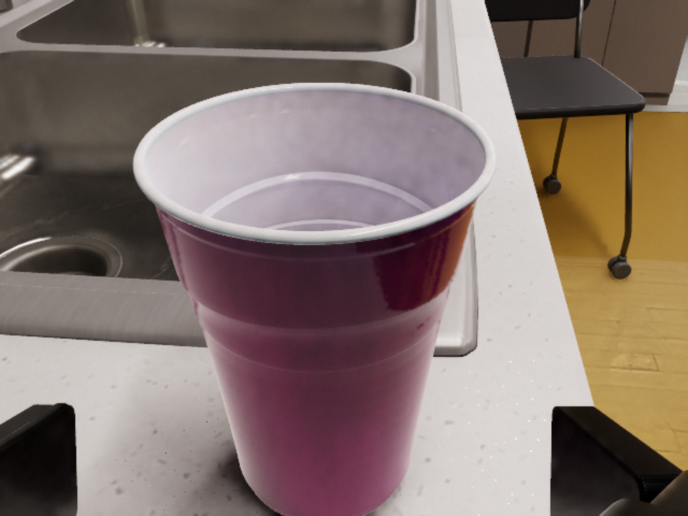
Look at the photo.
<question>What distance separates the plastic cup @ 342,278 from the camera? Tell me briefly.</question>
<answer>147mm or so.</answer>
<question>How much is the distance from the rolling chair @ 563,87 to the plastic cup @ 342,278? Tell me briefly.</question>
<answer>The distance is about 1711mm.</answer>
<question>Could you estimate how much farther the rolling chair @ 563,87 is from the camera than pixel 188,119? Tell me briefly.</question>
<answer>By about 1514mm.</answer>
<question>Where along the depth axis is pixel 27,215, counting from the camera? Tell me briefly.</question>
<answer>Approximately 635mm.</answer>
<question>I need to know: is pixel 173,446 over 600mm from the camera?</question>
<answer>No</answer>
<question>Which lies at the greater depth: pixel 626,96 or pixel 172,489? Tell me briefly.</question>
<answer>Pixel 626,96 is further away.</answer>
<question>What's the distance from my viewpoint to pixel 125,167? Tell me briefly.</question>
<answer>It's roughly 695mm from the lens.</answer>
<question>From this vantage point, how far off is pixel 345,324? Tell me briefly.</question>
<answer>Depth: 157mm.</answer>
